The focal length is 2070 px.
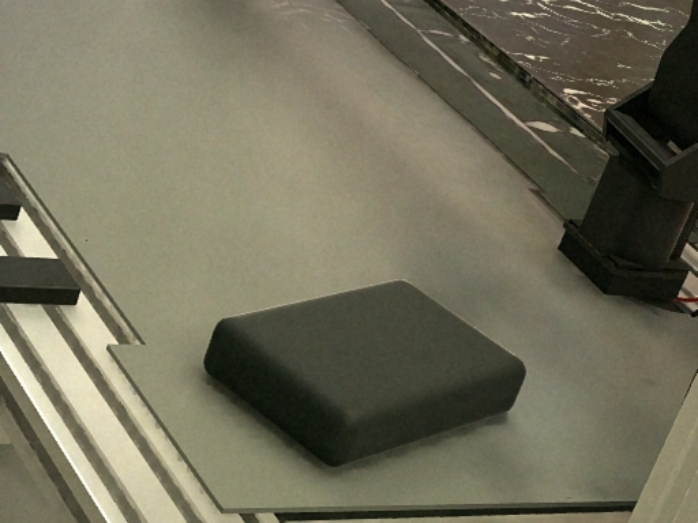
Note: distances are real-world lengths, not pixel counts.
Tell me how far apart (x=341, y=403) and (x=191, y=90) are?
454 millimetres

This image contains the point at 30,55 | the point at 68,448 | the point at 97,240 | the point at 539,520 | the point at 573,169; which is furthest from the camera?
the point at 573,169

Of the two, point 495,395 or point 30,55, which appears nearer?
point 495,395

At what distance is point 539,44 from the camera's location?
5.796 feet

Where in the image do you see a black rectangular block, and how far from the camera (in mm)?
[314,368], 1031 mm

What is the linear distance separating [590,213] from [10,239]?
398 millimetres

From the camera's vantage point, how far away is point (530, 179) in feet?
4.817

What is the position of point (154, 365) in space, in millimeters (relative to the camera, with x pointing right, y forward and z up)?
(-99, 1055, -53)

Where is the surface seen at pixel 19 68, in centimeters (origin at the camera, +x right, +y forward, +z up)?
(-21.4, 134.4, 12.5)

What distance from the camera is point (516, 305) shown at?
127.0 centimetres

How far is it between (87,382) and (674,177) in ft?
1.429

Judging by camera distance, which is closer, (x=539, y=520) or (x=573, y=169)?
(x=539, y=520)

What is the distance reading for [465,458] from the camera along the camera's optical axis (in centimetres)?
107.6

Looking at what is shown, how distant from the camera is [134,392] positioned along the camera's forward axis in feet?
3.383

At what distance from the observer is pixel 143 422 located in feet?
3.309

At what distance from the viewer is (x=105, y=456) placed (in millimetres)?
970

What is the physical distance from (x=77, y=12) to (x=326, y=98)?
18.7 centimetres

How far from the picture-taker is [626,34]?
1.886 meters
